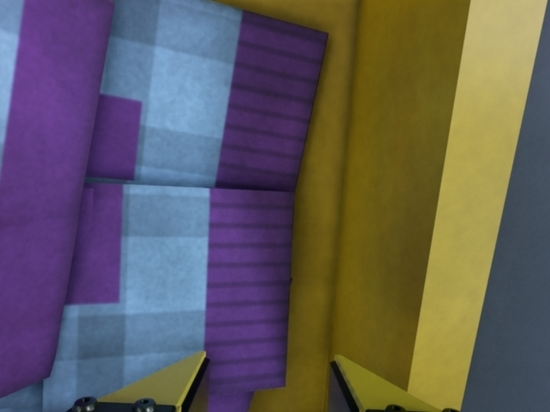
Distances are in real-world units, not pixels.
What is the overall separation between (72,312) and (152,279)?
1.01 inches

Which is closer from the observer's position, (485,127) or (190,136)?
(485,127)

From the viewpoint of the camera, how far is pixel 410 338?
11.5cm

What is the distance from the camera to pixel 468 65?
92 mm

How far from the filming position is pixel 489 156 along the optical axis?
101 mm

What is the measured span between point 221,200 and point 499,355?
0.192m

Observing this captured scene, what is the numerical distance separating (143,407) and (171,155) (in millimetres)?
86

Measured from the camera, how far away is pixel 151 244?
12.6 cm

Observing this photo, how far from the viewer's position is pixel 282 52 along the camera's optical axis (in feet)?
0.435

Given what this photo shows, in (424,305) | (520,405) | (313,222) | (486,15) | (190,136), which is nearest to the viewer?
(486,15)

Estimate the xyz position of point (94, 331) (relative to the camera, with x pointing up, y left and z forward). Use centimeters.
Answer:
(-4.0, 5.8, 12.2)

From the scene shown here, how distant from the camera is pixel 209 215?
132mm

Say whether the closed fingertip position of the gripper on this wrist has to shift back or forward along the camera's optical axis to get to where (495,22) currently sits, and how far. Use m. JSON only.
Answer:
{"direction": "back", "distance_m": 0.018}

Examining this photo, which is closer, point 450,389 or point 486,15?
point 486,15

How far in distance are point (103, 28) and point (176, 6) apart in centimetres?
2.7

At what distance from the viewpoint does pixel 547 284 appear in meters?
0.211

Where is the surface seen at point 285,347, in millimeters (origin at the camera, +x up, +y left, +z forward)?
(-53, -4, 143)

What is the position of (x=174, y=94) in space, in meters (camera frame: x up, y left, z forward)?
(0.038, 0.034, 0.128)

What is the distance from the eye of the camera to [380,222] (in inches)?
5.13

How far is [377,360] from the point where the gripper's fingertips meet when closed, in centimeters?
4.9

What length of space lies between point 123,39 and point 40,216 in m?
0.060

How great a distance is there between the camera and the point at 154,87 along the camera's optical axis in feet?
0.413

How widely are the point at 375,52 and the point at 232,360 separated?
11.9 cm

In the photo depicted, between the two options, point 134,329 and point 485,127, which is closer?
point 485,127

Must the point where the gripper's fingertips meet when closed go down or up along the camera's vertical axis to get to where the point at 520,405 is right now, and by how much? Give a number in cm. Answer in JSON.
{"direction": "down", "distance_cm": 7.2}

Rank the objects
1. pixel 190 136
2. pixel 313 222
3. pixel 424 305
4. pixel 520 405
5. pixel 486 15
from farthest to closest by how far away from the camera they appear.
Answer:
pixel 520 405 > pixel 313 222 > pixel 190 136 > pixel 424 305 > pixel 486 15

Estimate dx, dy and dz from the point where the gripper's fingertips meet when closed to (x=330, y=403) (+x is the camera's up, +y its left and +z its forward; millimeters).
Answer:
(-1, -19, -6)
